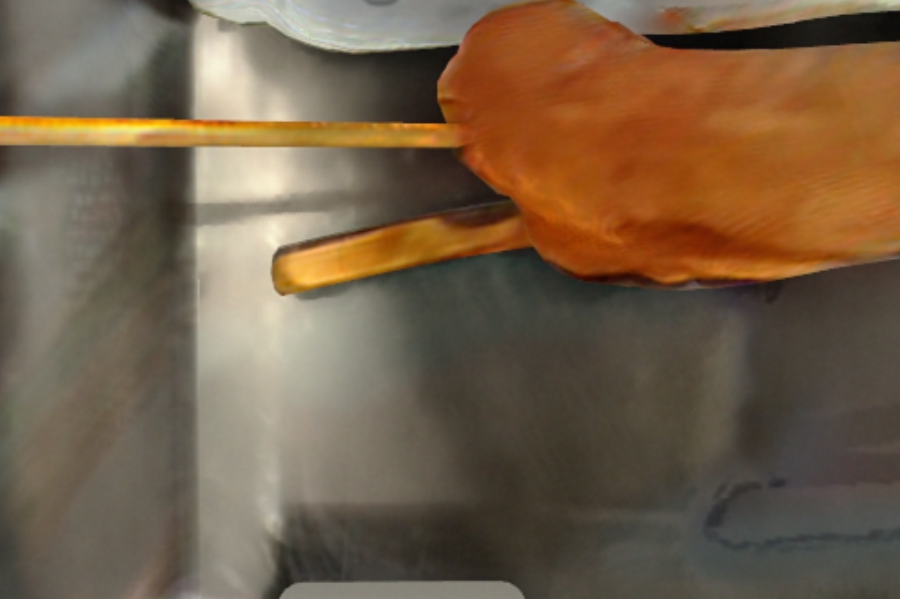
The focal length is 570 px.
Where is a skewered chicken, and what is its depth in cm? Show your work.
Position in the image: (764, 157)
Edges: (666, 47), (669, 290)
Size in pixels = sqrt((669 - 666)**2 + (290 - 47)**2) = 243 px
Actual size ~ 4.6 cm
Depth = focal length * actual size / size in pixels = 570 * 4.6 / 243 = 10.8 cm
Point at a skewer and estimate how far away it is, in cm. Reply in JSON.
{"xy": [136, 131], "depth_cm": 8.6}
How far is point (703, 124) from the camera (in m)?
0.104
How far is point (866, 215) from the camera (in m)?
0.107
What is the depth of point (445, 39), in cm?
11.4
